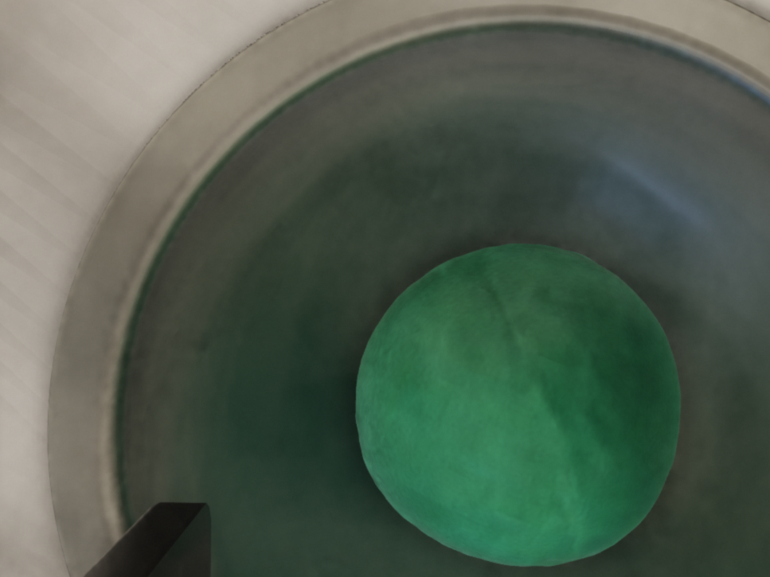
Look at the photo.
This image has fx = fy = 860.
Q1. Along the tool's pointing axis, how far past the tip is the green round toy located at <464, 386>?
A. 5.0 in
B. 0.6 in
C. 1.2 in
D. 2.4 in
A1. C

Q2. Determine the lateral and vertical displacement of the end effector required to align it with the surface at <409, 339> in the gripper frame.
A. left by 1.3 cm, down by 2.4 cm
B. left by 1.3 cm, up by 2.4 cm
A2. B

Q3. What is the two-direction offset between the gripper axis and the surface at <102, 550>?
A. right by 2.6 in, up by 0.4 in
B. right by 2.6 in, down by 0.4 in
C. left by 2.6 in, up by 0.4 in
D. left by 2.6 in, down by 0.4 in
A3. D

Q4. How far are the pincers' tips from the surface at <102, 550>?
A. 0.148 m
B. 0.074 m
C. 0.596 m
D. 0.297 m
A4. B

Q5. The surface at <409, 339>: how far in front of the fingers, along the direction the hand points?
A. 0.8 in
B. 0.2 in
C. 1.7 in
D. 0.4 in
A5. C

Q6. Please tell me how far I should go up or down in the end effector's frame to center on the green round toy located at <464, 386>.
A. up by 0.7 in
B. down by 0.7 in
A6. A

